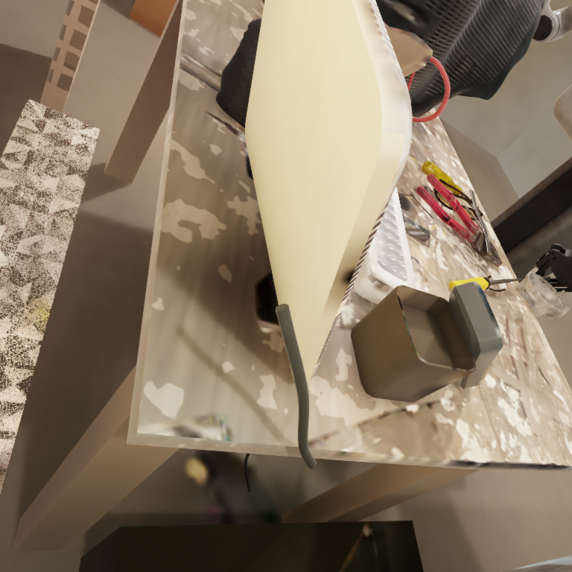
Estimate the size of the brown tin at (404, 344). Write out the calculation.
True size ≈ 12.2 cm
Edge pixels: (357, 368), (454, 319)
Size in the image = √((454 - 357)² + (368 - 319)²) = 109 px
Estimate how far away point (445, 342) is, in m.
0.508
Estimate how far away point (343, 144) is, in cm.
24.0
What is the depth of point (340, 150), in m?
0.245
